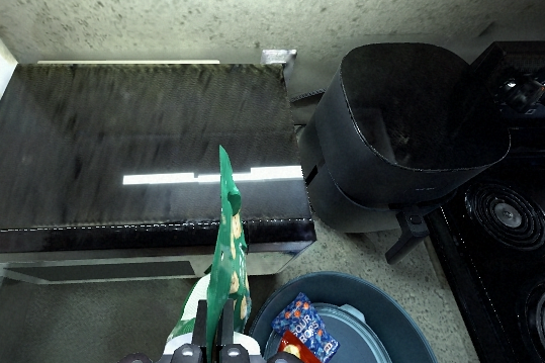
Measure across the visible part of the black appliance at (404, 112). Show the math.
Physical size: about 29.5 cm
Endpoints: (404, 42), (404, 203)
Apparent size = 203 - 42 = 161 px
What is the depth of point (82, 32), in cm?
52.5
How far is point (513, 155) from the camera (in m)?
0.719
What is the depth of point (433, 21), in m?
0.553
